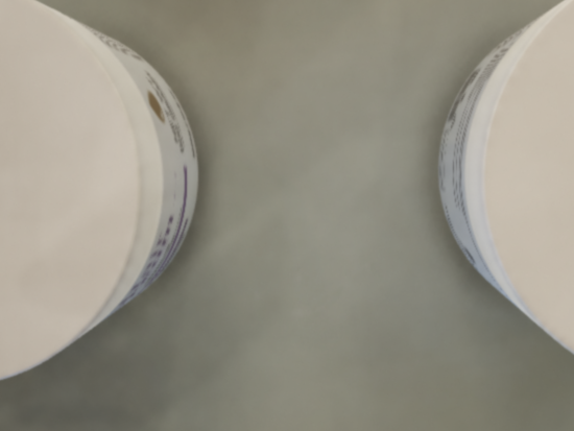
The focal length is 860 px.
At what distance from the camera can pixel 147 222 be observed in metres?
0.216

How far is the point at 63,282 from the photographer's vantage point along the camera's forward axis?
20.7cm

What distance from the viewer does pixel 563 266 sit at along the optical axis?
20.0 centimetres

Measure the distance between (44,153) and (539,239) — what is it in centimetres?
11.8

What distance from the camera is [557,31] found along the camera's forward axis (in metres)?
0.196

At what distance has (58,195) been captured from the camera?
0.673 ft

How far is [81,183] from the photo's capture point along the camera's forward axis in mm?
205

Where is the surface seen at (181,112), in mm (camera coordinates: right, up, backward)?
(-35, 34, -281)

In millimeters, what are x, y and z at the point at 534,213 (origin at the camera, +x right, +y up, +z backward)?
(56, 0, -199)

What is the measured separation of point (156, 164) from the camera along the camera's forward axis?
222 mm

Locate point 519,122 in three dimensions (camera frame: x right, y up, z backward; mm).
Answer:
(52, 21, -198)

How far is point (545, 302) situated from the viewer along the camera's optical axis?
7.90 inches

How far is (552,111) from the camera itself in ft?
0.647
